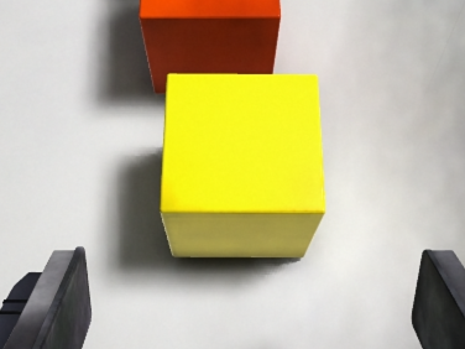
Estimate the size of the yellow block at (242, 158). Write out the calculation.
True span ≈ 6.6 cm
Endpoints: (242, 74), (242, 257)
Apparent span = 257 - 74 = 183 px
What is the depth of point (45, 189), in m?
0.227
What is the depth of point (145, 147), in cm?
23.4
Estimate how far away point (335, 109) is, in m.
0.241
